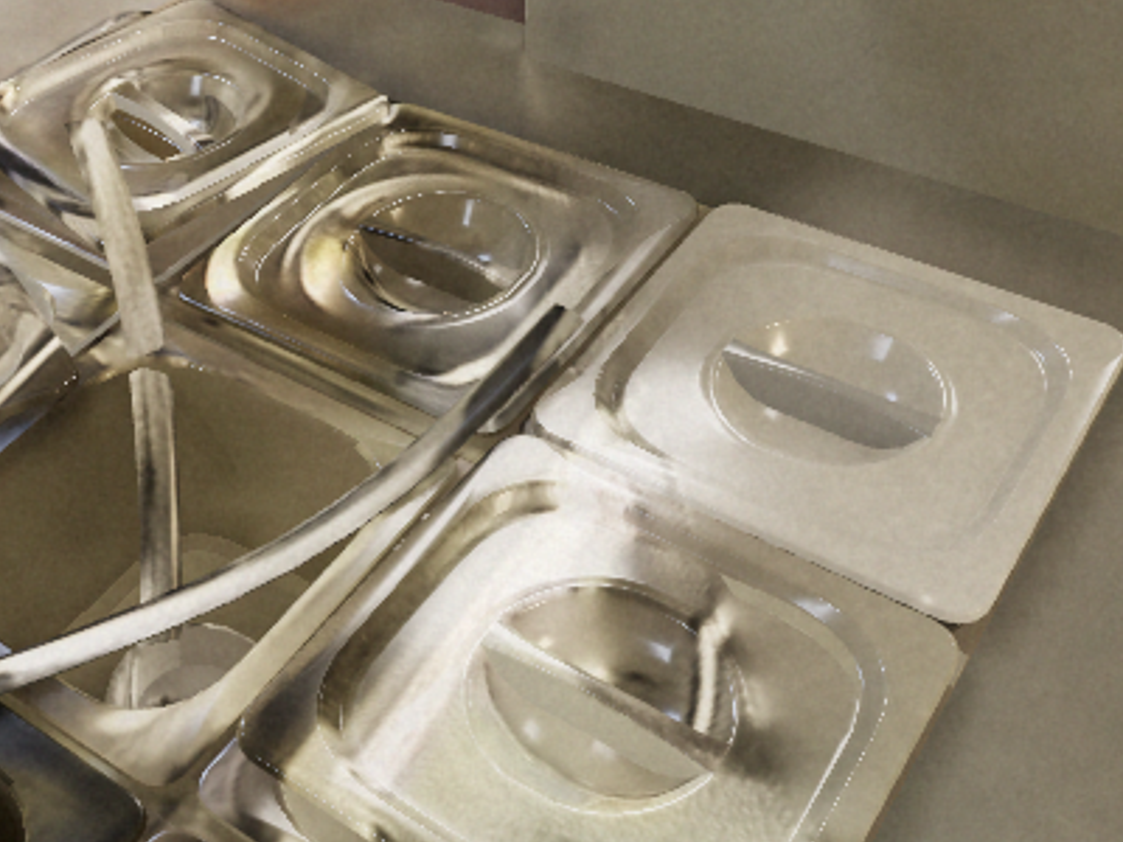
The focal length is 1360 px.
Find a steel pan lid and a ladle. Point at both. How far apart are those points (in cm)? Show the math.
Steel pan lid: pixel (916, 408), depth ≈ 48.6 cm
Ladle: pixel (136, 282), depth ≈ 53.3 cm
Difference in the image plane ≈ 29.2 cm
Depth difference = 53.3 - 48.6 = 4.7 cm
Straight-line distance = √(difference in the image plane² + depth difference²) = √(29.2² + 4.7²) = 29.6 cm
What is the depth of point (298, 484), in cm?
52.6
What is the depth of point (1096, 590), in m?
0.422
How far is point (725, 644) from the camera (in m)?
0.412
